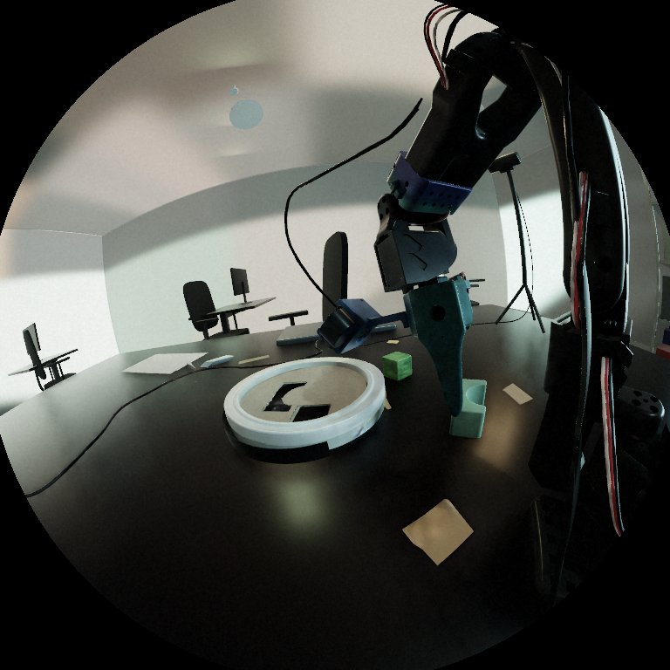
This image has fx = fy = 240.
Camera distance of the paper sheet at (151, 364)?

Roughly 53.7cm

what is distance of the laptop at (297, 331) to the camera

Roughly 61.7cm

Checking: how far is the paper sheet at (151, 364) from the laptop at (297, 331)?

Roughly 43.8cm

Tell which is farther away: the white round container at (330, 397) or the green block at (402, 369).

The green block

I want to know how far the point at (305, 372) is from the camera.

Roughly 31.2cm

